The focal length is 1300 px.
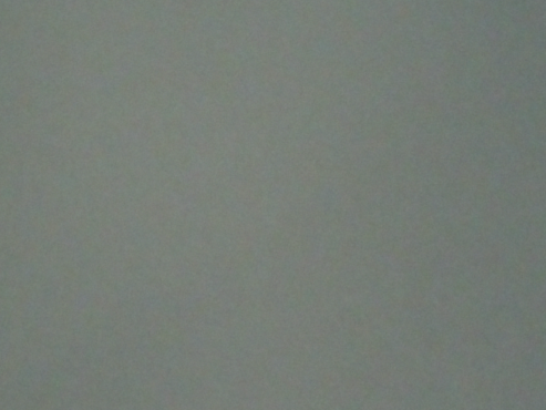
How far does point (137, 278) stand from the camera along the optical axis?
63.8cm

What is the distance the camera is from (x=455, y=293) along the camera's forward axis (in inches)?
24.48

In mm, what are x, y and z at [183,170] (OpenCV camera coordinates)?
(-43, -17, 627)

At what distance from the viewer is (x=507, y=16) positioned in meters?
0.598

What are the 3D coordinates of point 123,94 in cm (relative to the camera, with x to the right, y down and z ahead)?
(-7.2, -5.3, 62.4)

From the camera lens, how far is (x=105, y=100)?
0.625 m

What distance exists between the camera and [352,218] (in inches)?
24.46

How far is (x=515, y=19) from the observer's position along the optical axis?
598 millimetres

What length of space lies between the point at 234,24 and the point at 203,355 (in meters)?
0.162

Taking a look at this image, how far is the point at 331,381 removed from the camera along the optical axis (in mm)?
636

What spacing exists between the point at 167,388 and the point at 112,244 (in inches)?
3.06

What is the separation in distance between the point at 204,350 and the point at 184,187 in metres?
0.082

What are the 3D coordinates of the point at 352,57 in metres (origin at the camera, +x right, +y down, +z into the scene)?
(0.037, -0.069, 0.609)

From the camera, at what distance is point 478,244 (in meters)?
0.617

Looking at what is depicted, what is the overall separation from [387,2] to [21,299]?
231 millimetres

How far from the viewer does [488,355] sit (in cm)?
62.5

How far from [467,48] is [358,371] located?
0.164m

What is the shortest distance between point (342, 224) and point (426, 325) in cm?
6.4
